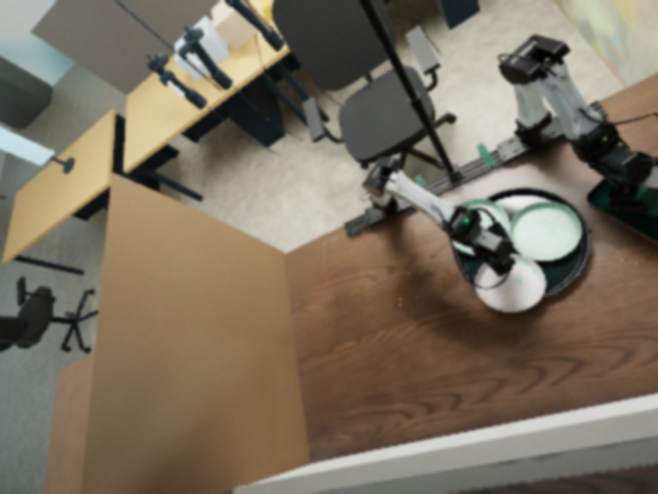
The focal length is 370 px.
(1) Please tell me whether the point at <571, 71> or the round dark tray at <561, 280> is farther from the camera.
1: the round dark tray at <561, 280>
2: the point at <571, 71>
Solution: 2
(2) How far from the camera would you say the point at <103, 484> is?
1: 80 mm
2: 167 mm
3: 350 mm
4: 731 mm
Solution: 4
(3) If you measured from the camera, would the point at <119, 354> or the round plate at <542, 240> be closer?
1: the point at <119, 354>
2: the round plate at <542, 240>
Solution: 1
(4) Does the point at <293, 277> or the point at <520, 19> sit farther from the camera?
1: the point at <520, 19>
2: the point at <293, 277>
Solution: 1
